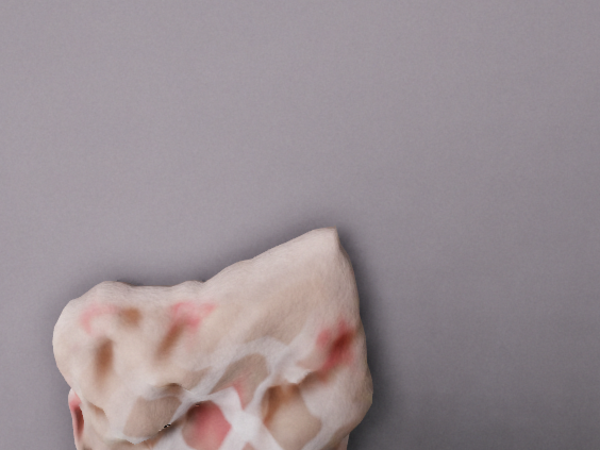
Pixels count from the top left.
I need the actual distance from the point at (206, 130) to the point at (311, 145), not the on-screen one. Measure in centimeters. 2.9cm
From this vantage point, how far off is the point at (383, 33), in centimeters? 13.8cm
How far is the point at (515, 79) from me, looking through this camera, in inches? 5.7in
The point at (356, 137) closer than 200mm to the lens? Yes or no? yes
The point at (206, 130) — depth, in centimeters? 13.6cm
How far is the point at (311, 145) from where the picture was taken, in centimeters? 14.0cm
